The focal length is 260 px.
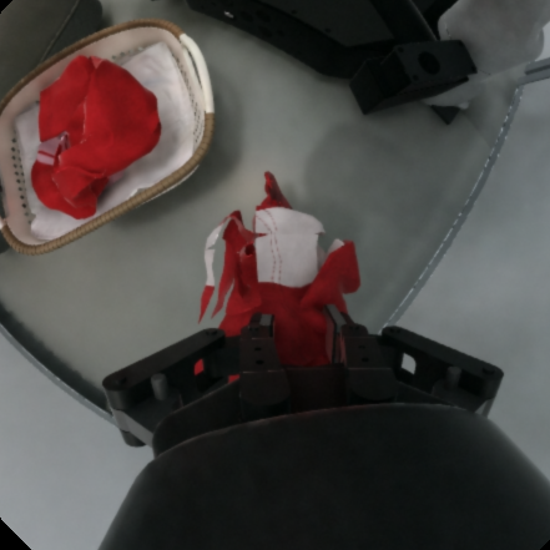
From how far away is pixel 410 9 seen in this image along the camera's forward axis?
16.3 centimetres

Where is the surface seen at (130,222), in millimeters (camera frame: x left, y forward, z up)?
(248, 396, 87)

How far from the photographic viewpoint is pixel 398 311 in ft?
1.19

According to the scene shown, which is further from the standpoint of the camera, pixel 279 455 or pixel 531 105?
pixel 531 105

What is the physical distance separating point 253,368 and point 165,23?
1.146 ft

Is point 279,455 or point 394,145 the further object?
point 394,145

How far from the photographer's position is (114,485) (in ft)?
1.08

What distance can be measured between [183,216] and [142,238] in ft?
0.28

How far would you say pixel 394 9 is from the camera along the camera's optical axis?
16.8cm

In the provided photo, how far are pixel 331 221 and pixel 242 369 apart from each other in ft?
1.16

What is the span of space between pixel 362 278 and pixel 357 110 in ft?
0.91

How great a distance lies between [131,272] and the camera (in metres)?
0.42

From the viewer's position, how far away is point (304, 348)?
0.14m

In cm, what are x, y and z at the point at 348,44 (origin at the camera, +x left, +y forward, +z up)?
(-7.8, 19.9, 25.1)

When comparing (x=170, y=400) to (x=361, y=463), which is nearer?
(x=361, y=463)

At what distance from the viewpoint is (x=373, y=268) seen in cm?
41.8

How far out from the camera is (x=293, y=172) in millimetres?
371

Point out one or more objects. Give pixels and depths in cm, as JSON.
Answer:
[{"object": "red clothing", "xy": [94, 112], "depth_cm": 15.6}]
